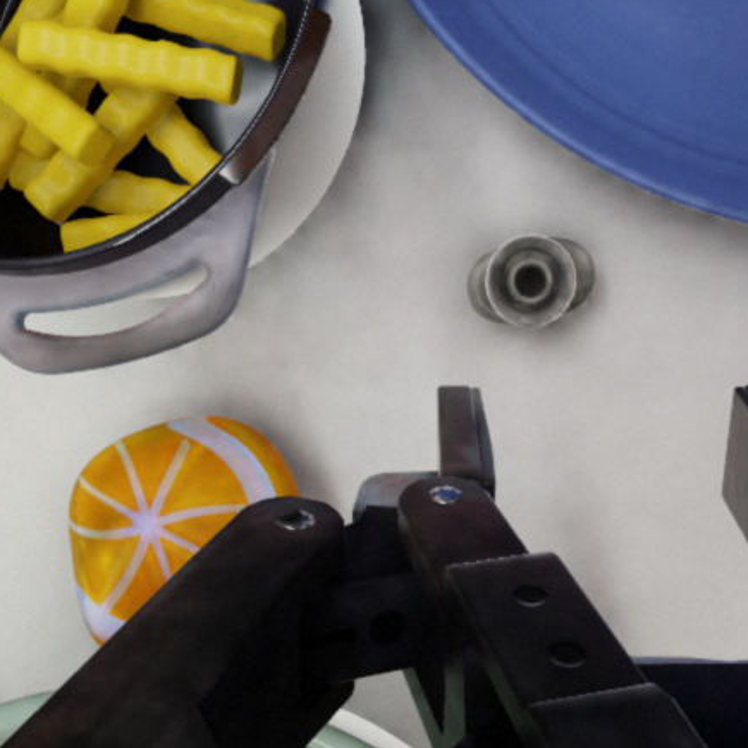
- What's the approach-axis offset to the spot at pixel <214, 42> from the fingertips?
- Something like 3.9 inches.
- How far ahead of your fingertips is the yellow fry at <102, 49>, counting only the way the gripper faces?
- The yellow fry at <102, 49>: 3.0 inches.
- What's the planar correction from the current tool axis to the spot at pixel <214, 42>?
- In the gripper's own frame, pointing the fingers straight at the spot at pixel <214, 42> calls for a shift of 3.2 inches to the left and 2.1 inches up.
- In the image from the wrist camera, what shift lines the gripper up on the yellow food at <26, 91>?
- Correction is 4.7 inches to the left and 1.7 inches up.
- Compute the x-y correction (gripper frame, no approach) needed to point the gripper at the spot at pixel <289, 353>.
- To center the spot at pixel <289, 353> on the tool axis, the gripper moves 2.5 inches to the left and 0.7 inches down.
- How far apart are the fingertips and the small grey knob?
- Estimated at 2.9 inches.
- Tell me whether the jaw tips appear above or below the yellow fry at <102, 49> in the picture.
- In the picture, the jaw tips are below the yellow fry at <102, 49>.
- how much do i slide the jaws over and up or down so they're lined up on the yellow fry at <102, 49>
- About 4.0 inches to the left and 2.1 inches up.
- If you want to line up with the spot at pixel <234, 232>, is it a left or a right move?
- Left, as far as I can tell.
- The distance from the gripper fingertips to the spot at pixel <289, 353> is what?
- Roughly 4.1 inches.
